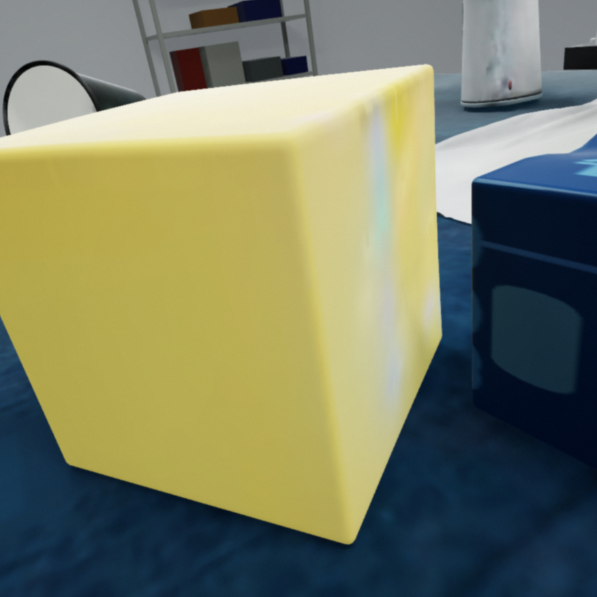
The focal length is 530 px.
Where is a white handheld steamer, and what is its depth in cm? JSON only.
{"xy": [495, 48], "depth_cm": 44.0}
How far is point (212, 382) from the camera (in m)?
0.087
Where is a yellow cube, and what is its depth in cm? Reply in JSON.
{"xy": [228, 358], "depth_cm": 8.3}
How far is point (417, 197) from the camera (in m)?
0.113
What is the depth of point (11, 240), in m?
0.091
